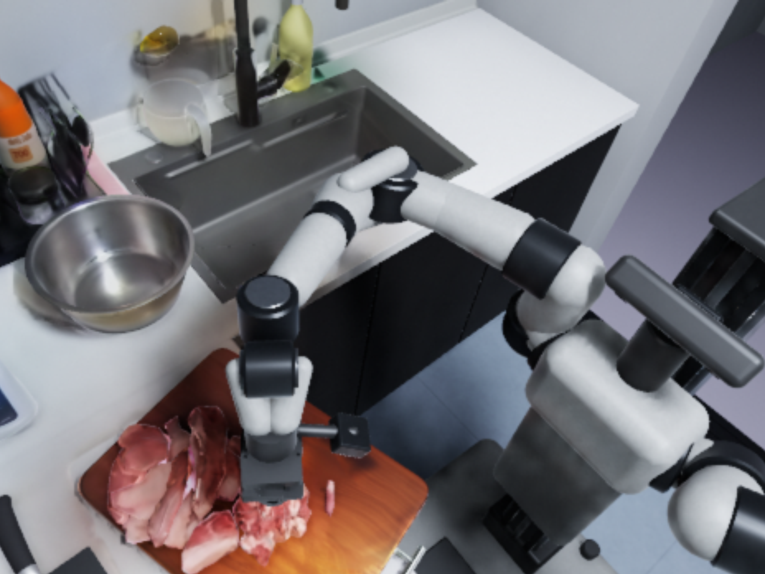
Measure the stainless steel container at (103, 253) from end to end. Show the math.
Actual size: about 25.1 cm
Endpoints: (36, 232), (181, 285)
Size in the image = sqrt((181 - 36)^2 + (285 - 232)^2) = 154 px
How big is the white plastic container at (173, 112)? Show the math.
Actual size: about 13.9 cm
Endpoints: (177, 79), (177, 146)
Size in the image = 146 - 79 = 67 px
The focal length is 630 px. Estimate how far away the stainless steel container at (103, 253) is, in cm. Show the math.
Distance from the camera = focal length * actual size / size in the image = 630 * 25.1 / 154 = 102.7 cm
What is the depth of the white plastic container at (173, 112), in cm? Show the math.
Distance from the camera = focal length * actual size / size in the image = 630 * 13.9 / 67 = 130.7 cm
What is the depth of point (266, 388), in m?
0.618
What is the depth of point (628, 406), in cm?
74.9
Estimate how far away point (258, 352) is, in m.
0.620
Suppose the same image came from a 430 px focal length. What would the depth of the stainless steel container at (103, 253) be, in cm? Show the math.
Distance from the camera = focal length * actual size / size in the image = 430 * 25.1 / 154 = 70.1 cm
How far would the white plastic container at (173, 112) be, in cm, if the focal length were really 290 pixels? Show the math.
Distance from the camera = focal length * actual size / size in the image = 290 * 13.9 / 67 = 60.2 cm
